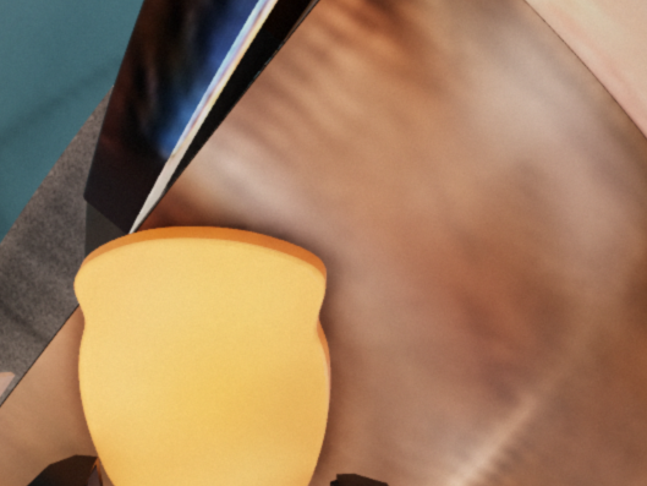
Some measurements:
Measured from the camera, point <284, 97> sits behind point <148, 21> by 3.0 cm.
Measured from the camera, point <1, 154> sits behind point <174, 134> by 43.1 cm.
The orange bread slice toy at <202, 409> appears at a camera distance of 12.0 cm.
